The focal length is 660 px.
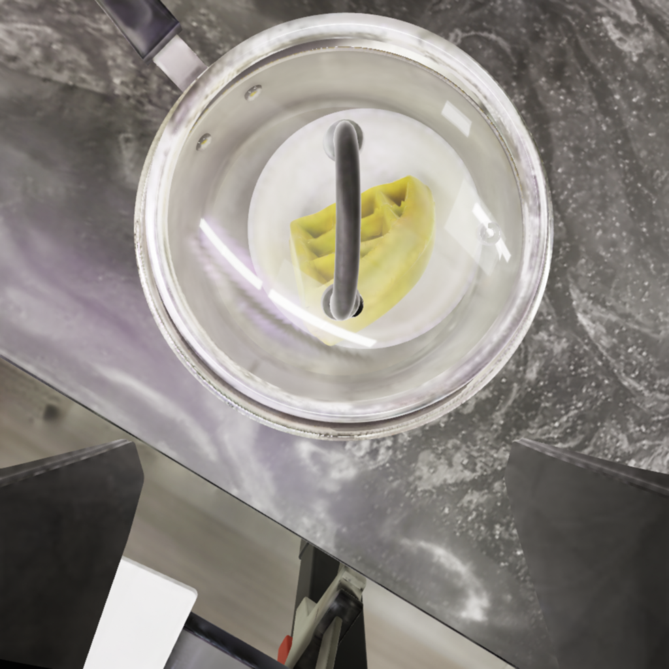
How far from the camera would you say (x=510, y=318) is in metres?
0.279

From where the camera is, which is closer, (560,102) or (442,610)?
(560,102)

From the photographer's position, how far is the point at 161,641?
367mm

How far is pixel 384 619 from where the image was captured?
1502 mm

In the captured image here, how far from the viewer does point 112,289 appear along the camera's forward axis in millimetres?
383

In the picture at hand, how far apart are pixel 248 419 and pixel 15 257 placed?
0.537ft

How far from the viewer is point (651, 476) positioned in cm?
8.4

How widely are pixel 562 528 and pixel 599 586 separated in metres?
0.013

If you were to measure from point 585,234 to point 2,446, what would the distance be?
143.7 cm

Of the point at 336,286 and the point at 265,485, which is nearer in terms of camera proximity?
the point at 336,286

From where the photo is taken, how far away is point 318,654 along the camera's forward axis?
426 mm

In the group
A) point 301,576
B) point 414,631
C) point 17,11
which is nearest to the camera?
point 17,11

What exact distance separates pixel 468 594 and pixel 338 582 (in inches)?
4.14

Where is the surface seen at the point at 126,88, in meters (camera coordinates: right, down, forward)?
(-0.117, -0.139, 0.373)

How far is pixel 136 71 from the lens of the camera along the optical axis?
373 mm

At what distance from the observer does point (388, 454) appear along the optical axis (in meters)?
0.389

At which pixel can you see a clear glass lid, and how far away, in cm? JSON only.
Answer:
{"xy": [409, 166], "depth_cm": 25.7}

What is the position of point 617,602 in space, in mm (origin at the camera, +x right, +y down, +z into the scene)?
(36, 35, 85)
